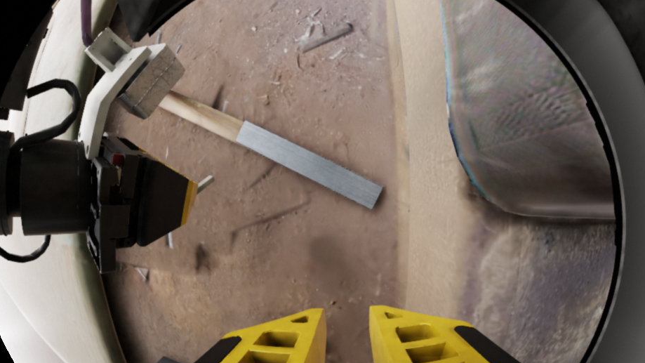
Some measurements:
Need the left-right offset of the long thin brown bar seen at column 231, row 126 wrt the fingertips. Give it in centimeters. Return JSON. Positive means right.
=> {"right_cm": -11.5}
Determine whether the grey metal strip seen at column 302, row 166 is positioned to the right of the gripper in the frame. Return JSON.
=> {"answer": false}
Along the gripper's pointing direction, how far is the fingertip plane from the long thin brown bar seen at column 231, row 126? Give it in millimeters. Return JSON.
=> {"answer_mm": 179}
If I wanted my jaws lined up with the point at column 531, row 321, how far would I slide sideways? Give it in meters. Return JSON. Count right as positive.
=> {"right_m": 0.110}
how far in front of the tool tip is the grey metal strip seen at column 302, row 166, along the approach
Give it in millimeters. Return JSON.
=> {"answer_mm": 164}
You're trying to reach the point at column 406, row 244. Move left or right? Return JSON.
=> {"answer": "right"}
